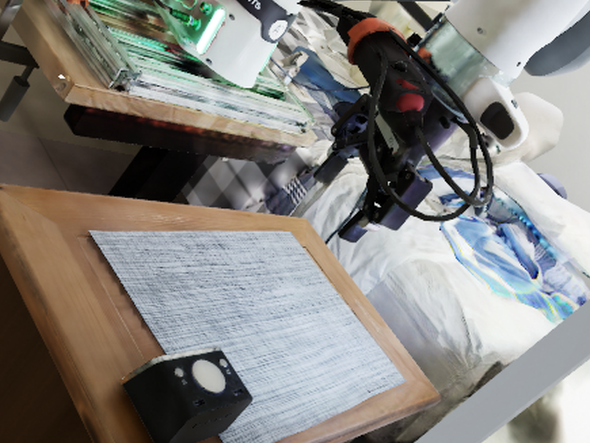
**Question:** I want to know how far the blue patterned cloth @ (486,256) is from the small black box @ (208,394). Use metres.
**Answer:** 1.246m.

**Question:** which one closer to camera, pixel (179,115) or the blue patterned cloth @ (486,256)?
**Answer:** Pixel (179,115).

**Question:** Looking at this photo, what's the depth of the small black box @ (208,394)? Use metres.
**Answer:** 0.650m.

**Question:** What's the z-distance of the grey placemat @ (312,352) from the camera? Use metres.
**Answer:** 0.952m.

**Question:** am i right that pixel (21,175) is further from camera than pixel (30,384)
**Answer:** Yes.

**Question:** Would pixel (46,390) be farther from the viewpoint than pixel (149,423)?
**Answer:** Yes.

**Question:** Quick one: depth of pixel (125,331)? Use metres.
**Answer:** 0.741m.

